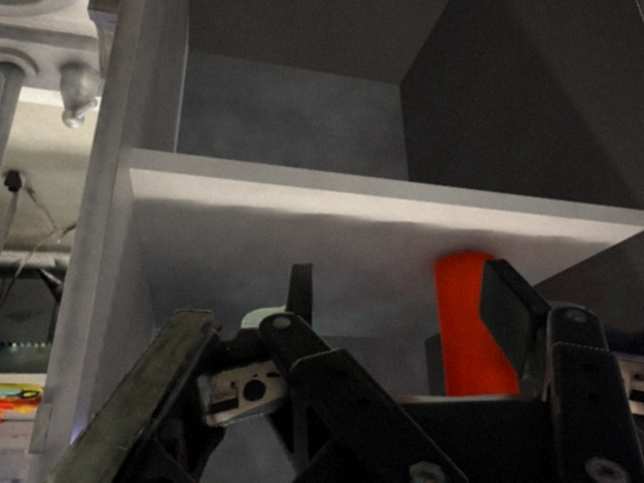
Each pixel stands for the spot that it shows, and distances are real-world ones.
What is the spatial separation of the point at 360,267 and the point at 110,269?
15.3 cm

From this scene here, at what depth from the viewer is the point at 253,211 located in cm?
22.3

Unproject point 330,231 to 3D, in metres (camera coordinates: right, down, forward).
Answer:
(0.004, -0.005, 0.244)

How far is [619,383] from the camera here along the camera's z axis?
9.2cm

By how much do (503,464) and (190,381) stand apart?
0.199ft

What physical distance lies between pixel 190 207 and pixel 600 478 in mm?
182

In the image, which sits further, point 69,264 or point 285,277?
point 285,277

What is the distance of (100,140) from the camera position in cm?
16.4

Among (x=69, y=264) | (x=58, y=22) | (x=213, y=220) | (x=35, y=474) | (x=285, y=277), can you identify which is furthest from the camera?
(x=58, y=22)

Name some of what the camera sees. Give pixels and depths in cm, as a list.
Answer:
- faucet handle (82, 98): 40.7 cm

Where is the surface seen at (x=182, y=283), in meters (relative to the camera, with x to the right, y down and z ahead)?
(-0.086, 0.026, 0.309)

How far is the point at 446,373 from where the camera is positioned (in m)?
0.253

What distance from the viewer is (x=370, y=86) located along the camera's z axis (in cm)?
57.2

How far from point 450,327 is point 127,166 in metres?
0.170

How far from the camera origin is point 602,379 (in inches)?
3.65

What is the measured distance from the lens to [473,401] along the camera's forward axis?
99 millimetres

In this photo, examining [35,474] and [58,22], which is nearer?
[35,474]

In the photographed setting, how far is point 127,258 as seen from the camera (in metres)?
0.205
